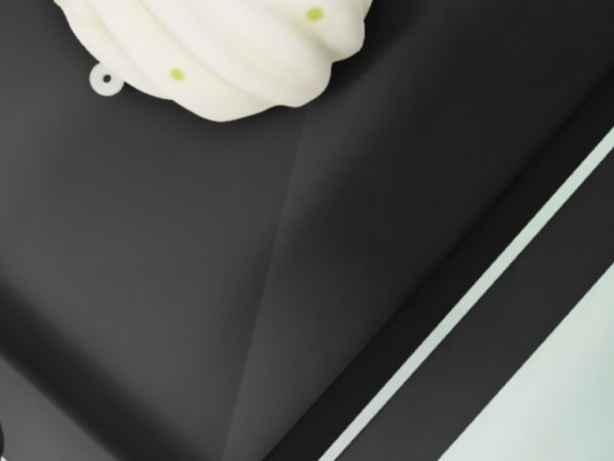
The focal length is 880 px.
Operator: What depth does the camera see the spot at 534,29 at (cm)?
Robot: About 16.0 centimetres.
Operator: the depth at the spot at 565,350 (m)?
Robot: Roughly 0.150 metres.
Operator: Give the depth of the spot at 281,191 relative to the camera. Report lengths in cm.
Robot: Roughly 15.8 centimetres from the viewpoint.
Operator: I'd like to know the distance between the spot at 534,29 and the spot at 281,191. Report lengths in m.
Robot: About 0.054 metres apart.
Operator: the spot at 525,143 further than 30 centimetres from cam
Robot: No
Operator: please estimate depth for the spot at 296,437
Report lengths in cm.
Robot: About 15.5 centimetres from the camera.
